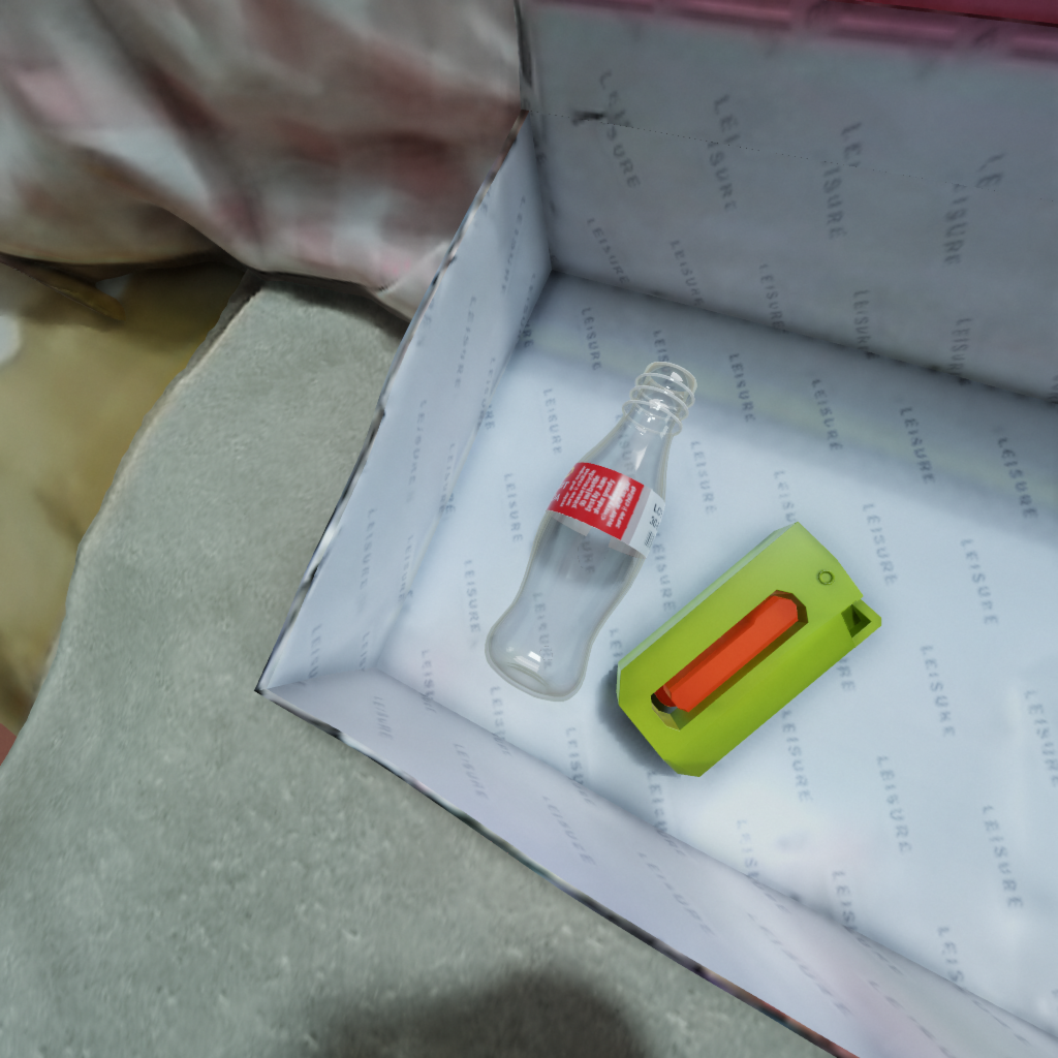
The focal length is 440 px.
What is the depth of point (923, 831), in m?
0.122
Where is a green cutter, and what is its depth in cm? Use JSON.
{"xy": [742, 627], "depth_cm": 12.3}
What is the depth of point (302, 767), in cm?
15.0
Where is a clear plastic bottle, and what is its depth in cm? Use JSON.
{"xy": [523, 645], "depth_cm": 11.7}
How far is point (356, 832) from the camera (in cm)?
14.3
